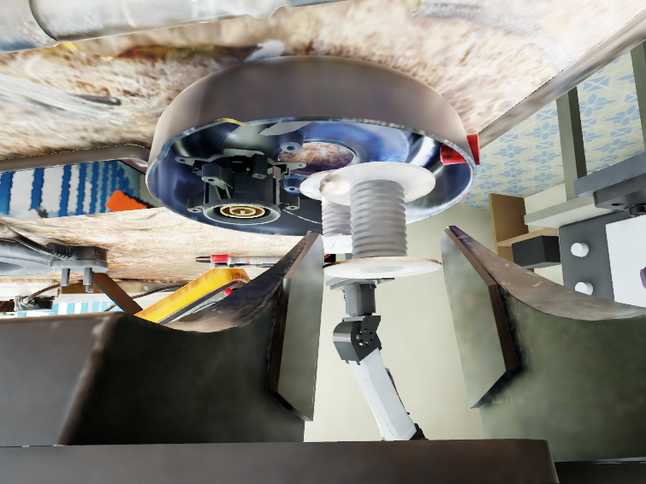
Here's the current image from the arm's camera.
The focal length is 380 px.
In this image, which is closer: the clear handled screwdriver seen at column 70, row 13 or the black kettle base connector seen at column 258, row 190?
the clear handled screwdriver
Checking: how far is the black kettle base connector seen at column 258, row 190 from the clear handled screwdriver seen at column 70, row 13?
9.3 centimeters
Could you work out the distance between the white solder spool seen at column 350, row 185 and point column 349, row 81?
4.6 centimeters
Report the depth value at the white solder spool seen at column 350, row 185.
15.8 centimeters
what depth is point column 8, row 285 at
56.7 centimeters
How far is point column 271, row 191 from me, looking through this camera?
18.6 centimeters
I need to know which of point column 164, row 115 and point column 279, row 62 is farther from the camera.
point column 164, row 115
Point column 349, row 81 is how far from the camera?
12.1 centimeters
